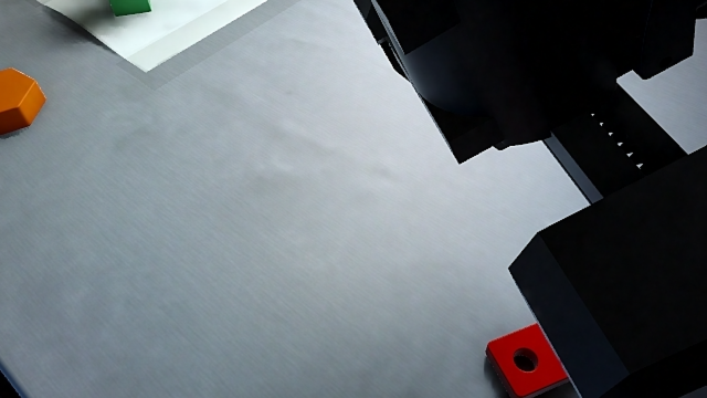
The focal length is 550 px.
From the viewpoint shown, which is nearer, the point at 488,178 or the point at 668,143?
the point at 668,143

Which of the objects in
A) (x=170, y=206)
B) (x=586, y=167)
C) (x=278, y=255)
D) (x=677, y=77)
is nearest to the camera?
(x=586, y=167)

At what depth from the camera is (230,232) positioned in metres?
0.285

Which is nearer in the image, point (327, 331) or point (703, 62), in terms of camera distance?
point (327, 331)

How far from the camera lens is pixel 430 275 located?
264 mm

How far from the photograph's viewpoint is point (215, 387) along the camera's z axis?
23.3cm

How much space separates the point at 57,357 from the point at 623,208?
0.777ft

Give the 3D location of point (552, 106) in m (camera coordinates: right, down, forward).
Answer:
(0.047, -0.022, 0.131)

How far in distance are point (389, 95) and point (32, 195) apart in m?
0.215

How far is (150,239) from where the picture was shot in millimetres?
284

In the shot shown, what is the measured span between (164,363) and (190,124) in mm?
155

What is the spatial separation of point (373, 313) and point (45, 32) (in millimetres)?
337

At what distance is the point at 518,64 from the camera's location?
119mm

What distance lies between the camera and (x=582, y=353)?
10.8 cm

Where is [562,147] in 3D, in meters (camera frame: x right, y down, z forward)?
(0.051, -0.013, 0.135)

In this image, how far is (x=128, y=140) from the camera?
33.3 cm

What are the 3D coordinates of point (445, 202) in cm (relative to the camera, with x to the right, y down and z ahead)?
(4.9, 0.2, 29.3)

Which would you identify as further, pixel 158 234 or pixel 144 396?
pixel 158 234

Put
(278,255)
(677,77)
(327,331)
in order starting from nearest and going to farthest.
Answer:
(327,331) → (278,255) → (677,77)

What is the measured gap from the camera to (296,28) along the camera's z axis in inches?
15.90

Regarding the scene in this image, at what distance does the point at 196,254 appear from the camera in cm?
27.7

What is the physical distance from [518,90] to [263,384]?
0.166m
